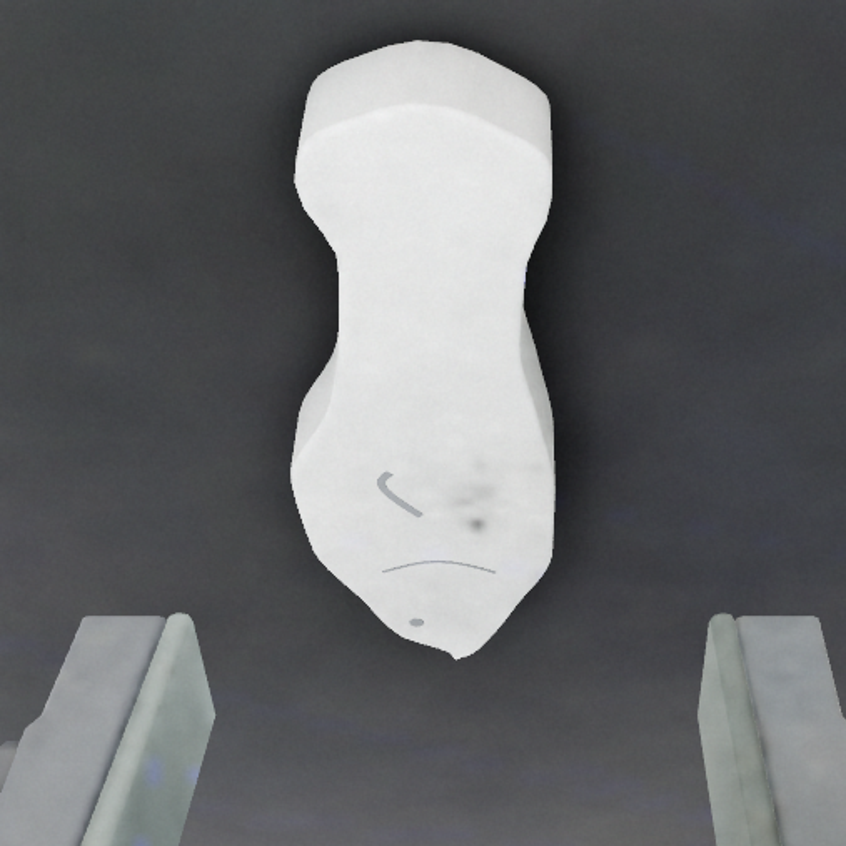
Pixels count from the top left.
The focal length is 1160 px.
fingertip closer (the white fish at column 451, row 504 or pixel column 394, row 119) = The white fish at column 451, row 504
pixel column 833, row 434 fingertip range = 7 cm
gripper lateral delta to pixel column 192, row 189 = 3 cm left
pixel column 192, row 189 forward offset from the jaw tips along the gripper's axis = 3 cm
